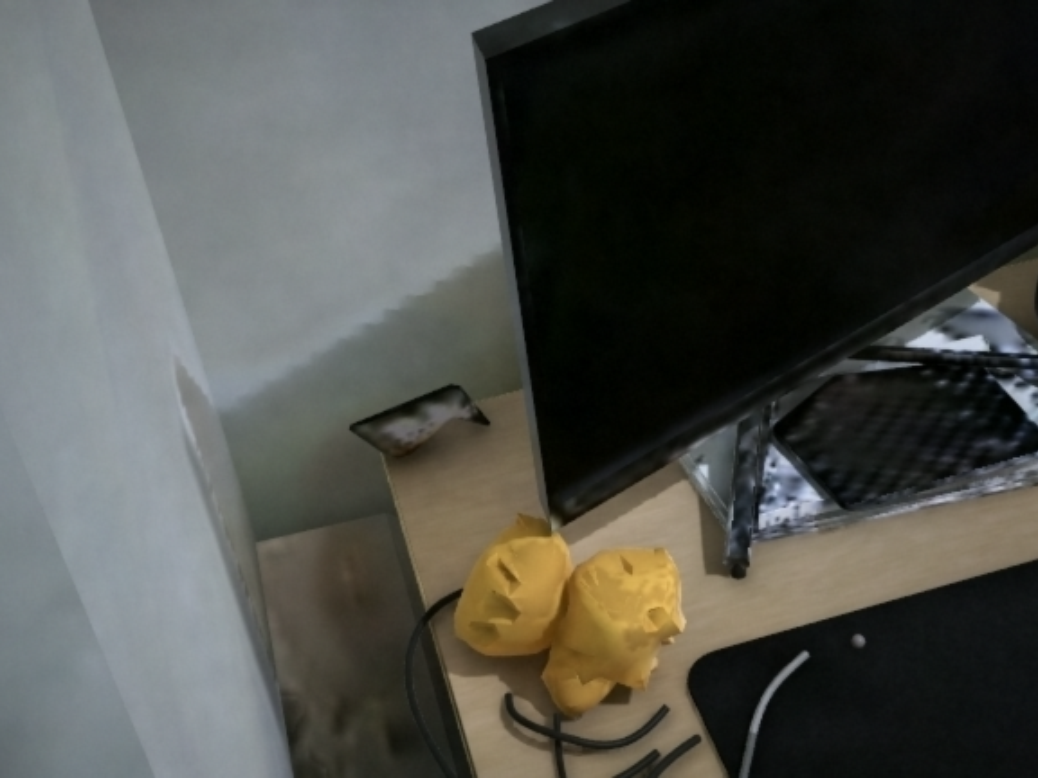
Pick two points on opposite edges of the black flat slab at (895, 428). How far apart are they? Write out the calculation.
Physical size ~ 16.8 cm
Opposite edges: (795, 457), (1010, 395)
Size in the image = sqrt((1010 - 795)**2 + (457 - 395)**2) = 224 px
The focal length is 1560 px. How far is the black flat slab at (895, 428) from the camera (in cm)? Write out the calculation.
Depth = focal length * physical size / size in the image = 1560 * 16.8 / 224 = 117.0 cm
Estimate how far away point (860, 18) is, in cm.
91.0
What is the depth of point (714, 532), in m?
1.101
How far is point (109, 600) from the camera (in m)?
0.573
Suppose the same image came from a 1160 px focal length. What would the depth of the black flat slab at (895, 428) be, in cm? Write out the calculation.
Depth = focal length * physical size / size in the image = 1160 * 16.8 / 224 = 87.0 cm
